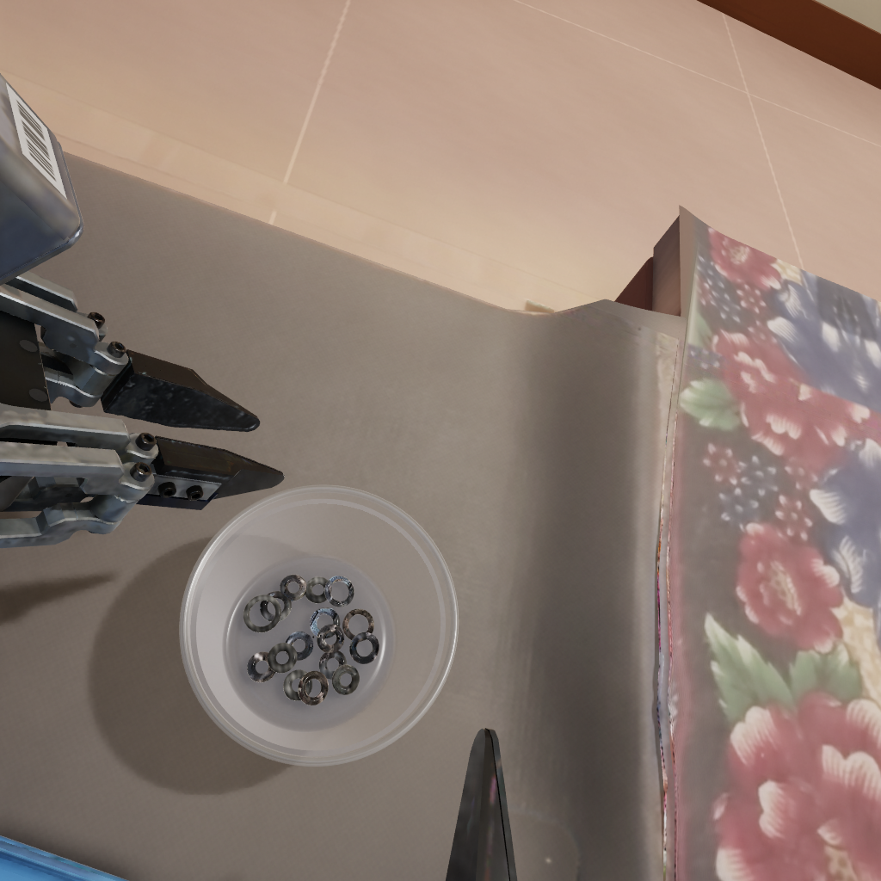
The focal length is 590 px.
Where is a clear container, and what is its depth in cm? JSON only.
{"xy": [323, 536], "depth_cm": 32.4}
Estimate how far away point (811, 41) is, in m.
1.404
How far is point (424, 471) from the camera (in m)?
0.387
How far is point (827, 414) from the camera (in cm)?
53.3
